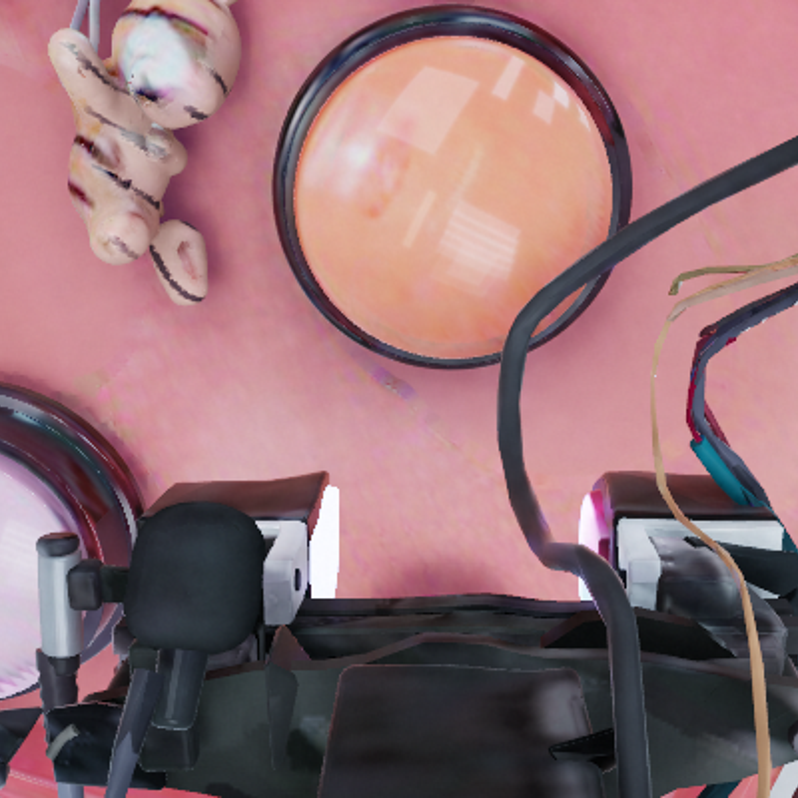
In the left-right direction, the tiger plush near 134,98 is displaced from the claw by 7.1 centimeters left.
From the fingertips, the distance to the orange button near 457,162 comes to 7.8 centimeters.
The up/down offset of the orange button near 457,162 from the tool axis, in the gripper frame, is 6.2 centimeters up.
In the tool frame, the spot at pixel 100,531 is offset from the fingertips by 8.9 centimeters left, 3.1 centimeters down and 6.3 centimeters forward.
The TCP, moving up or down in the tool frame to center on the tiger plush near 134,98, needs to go 7.5 centimeters up.
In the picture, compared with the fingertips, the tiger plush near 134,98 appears higher.
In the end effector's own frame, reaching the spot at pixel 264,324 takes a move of 5.0 centimeters left, 1.7 centimeters up and 8.8 centimeters forward.
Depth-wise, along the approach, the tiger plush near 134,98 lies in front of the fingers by 6.0 centimeters.
